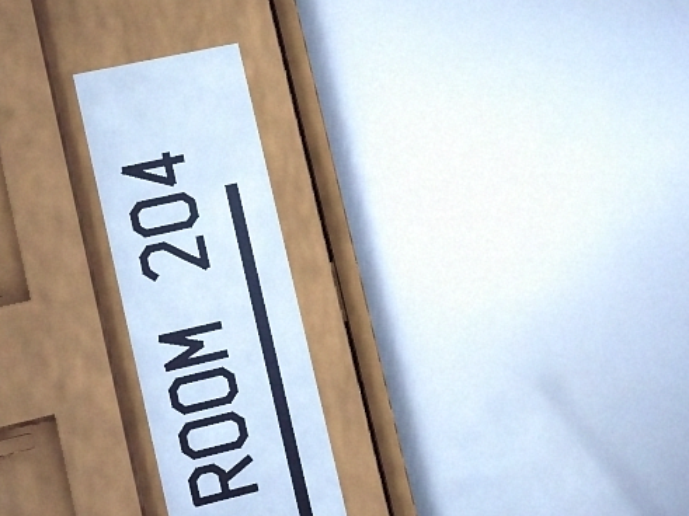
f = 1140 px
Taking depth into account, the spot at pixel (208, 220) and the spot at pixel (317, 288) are 20 millimeters apart.
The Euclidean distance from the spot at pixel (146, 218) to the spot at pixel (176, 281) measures 11 millimeters.
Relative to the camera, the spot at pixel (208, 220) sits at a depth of 179 millimeters.
